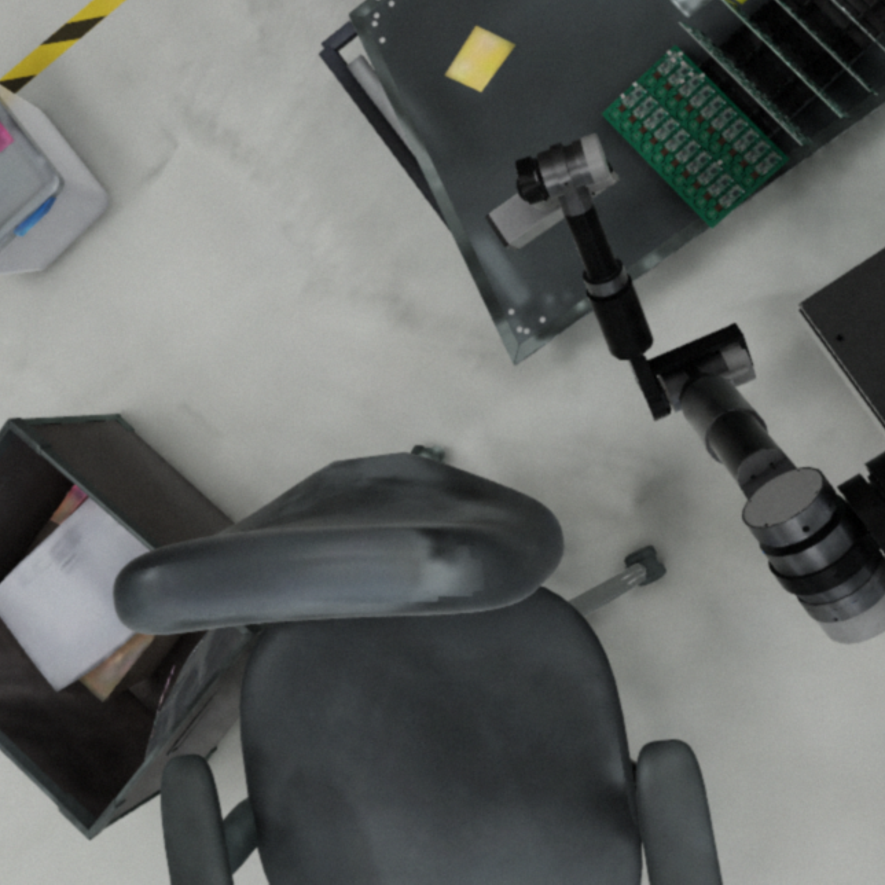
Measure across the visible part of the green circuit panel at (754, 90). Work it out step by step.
Real span ≈ 21.7 cm
Endpoints: (690, 26), (809, 145)
Apparent span = √((809 − 690)² + (145 − 26)²) = 168 px
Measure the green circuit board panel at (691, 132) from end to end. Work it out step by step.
Real span ≈ 21.8 cm
Endpoints: (639, 78), (750, 193)
Apparent span = √((750 − 639)² + (193 − 78)²) = 160 px
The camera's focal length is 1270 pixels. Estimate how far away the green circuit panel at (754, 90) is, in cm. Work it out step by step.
Depth = focal length × real span ÷ apparent span = 1270 × 21.7 ÷ 168 = 164.0 cm
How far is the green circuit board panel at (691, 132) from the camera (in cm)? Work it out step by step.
Depth = focal length × real span ÷ apparent span = 1270 × 21.8 ÷ 160 = 173.0 cm
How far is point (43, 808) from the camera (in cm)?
222.0
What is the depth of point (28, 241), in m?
2.050
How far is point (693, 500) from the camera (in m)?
1.916
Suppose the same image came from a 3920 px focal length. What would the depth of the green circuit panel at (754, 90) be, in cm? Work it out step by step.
Depth = focal length × real span ÷ apparent span = 3920 × 21.7 ÷ 168 = 506.3 cm
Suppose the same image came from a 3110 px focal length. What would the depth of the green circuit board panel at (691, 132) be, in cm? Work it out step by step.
Depth = focal length × real span ÷ apparent span = 3110 × 21.8 ÷ 160 = 423.7 cm
